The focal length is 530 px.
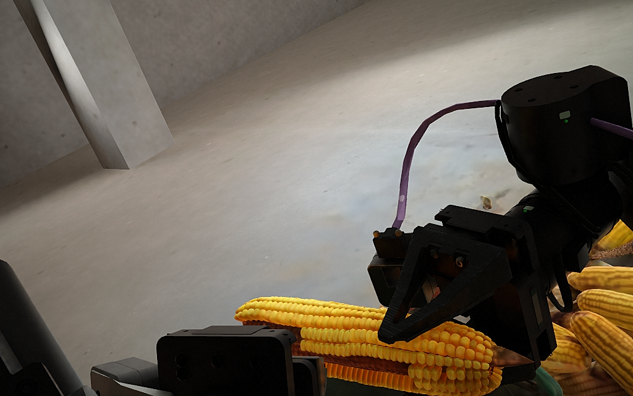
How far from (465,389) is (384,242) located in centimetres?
13.1

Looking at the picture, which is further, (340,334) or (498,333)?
(498,333)

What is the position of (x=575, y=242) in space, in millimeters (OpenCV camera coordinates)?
(168, 29, 346)

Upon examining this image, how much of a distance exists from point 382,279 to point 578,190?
15.1 cm

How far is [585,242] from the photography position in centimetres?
34.4

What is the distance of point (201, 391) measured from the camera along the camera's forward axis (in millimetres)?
233

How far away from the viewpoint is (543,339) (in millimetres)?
346

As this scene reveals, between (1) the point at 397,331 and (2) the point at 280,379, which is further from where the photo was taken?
(1) the point at 397,331

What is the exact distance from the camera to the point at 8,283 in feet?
0.583

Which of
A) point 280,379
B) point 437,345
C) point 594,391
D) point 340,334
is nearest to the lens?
point 280,379

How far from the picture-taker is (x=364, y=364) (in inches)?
12.98

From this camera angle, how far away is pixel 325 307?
354 millimetres

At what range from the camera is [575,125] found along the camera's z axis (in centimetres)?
33.3

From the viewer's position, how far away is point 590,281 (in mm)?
732

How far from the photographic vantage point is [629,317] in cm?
64.8

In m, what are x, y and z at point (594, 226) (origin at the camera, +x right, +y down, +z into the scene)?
(0.180, 0.018, 0.346)

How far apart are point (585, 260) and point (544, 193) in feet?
0.161

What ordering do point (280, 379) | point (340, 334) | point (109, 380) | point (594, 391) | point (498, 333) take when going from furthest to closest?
1. point (594, 391)
2. point (498, 333)
3. point (340, 334)
4. point (109, 380)
5. point (280, 379)

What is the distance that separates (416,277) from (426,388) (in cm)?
6.6

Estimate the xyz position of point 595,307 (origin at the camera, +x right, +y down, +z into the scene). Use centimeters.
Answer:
(35.7, 14.0, 68.3)

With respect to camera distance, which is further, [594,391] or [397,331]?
[594,391]

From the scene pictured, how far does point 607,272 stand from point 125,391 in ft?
2.222

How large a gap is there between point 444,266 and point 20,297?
23.2 cm
